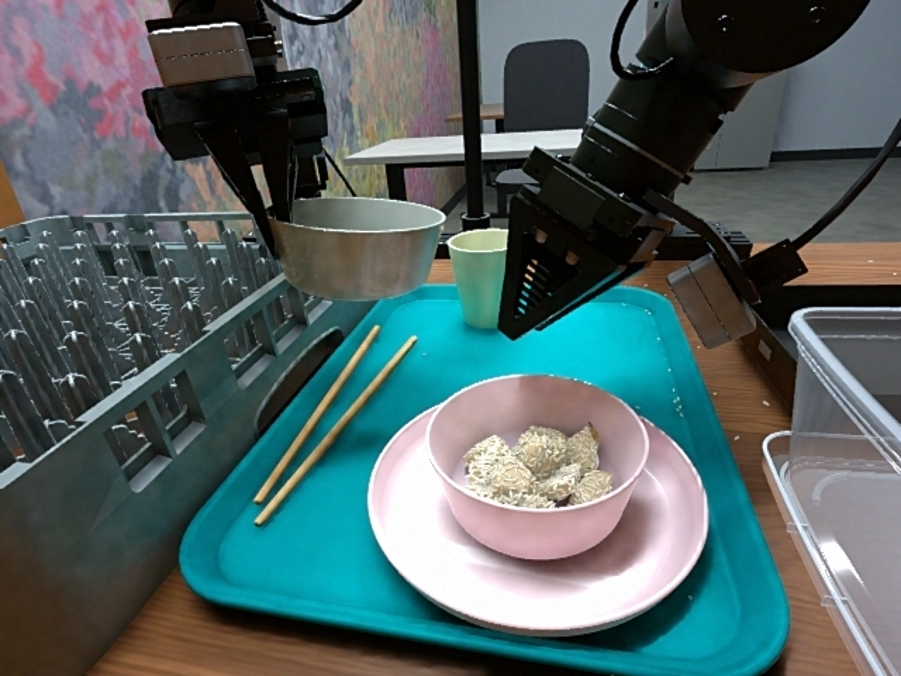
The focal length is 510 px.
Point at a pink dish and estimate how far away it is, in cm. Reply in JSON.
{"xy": [531, 397], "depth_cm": 33.6}
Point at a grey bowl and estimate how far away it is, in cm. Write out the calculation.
Location: (361, 251)
Edge pixels: (277, 249), (436, 249)
Size in the image = 436 - 277 = 159 px
Real size: about 9.9 cm
Depth = focal length * real size / size in the image = 510 * 9.9 / 159 = 31.8 cm
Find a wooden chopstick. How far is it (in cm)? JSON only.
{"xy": [287, 461], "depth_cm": 34.8}
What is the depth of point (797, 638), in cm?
23.0
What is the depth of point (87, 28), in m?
1.05
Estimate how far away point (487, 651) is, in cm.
21.7
